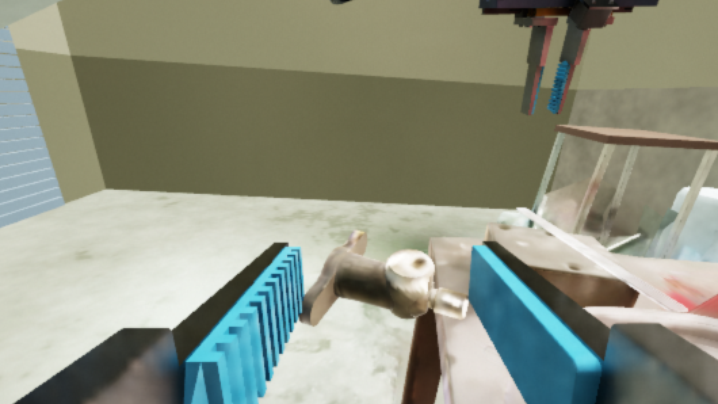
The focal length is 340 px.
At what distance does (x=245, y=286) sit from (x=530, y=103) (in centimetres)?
38.3

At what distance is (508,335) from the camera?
58mm

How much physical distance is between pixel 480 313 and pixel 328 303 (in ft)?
0.14

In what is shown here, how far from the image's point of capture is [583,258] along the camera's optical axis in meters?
0.26

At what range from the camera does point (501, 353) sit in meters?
0.06

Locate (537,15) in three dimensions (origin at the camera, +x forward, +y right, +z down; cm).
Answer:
(31.6, 16.6, -16.7)

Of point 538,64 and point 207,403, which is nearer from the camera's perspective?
point 207,403

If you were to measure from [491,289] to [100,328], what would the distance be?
1923 millimetres

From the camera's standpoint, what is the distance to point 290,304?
0.07 metres

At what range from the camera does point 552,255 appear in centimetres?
26.2

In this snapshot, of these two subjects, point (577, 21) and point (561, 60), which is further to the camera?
point (561, 60)

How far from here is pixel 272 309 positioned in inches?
2.45

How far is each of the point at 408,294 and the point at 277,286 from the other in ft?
0.12

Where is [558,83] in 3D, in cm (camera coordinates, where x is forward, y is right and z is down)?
(36.0, 21.7, -12.3)

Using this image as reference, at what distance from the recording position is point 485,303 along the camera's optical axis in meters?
0.07

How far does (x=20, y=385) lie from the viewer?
121.6 centimetres

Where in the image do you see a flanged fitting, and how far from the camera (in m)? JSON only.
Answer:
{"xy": [394, 286], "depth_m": 0.086}

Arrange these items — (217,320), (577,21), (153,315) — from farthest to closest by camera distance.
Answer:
(153,315)
(577,21)
(217,320)
